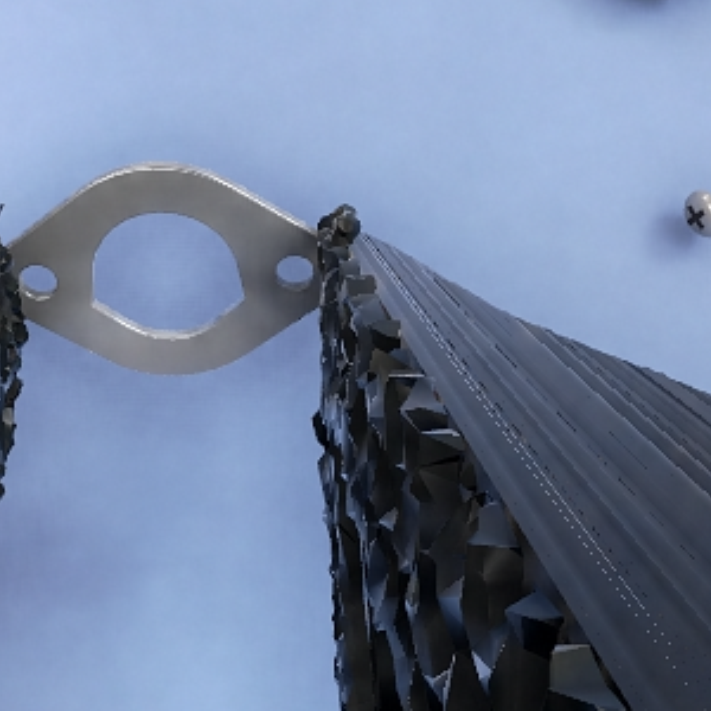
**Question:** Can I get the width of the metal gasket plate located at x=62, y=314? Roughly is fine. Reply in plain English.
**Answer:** Best guess: 2 centimeters.

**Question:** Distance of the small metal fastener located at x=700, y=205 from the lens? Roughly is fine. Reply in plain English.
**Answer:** Approximately 12 centimeters.

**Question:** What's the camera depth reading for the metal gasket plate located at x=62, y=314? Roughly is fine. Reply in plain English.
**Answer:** Close to 10 centimeters.

